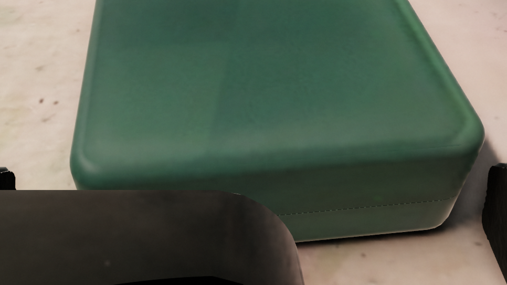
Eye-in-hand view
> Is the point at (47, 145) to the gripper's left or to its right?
left
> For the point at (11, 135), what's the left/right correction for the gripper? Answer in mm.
left 57 mm
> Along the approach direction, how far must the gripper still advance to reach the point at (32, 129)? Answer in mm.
27 mm
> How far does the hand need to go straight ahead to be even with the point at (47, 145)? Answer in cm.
2.3 cm
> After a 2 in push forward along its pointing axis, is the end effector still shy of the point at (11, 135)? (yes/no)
no
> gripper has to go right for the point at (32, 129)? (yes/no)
no
